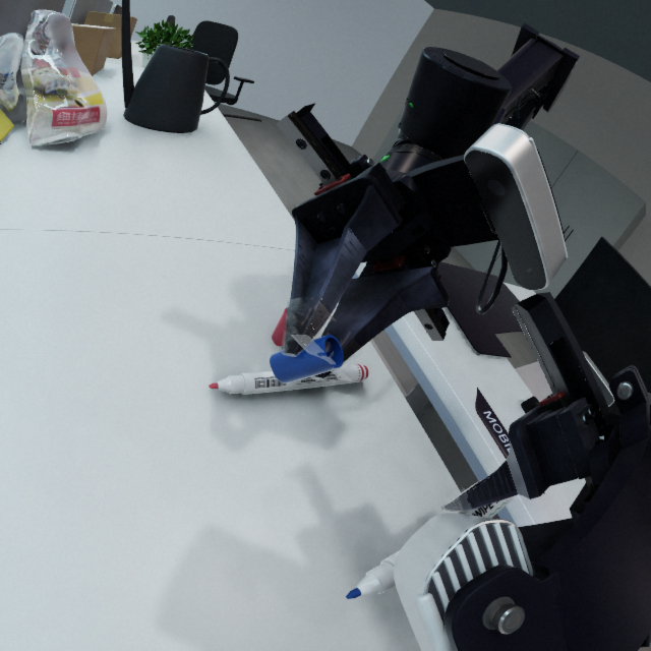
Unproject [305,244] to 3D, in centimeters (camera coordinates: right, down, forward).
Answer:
(-1.1, -4.4, 18.0)

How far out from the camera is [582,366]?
9.4 centimetres

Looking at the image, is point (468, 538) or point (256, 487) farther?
point (256, 487)

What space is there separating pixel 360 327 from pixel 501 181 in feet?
0.296

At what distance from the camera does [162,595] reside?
0.114 meters

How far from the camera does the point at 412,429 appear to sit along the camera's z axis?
27.6cm

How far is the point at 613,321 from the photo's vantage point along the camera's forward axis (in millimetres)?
530

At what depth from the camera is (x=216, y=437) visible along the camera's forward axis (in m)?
0.194

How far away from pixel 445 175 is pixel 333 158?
5.7cm

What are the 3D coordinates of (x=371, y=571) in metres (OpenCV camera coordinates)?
(0.019, 0.103, 0.115)

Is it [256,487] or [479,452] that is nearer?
[256,487]

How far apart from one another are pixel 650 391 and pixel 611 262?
0.281m

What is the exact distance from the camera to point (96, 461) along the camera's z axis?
0.145 meters

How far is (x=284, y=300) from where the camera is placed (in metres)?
0.321

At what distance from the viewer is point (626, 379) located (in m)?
0.079

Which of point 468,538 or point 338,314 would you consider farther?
point 338,314

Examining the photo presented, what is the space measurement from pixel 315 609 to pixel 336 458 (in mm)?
106
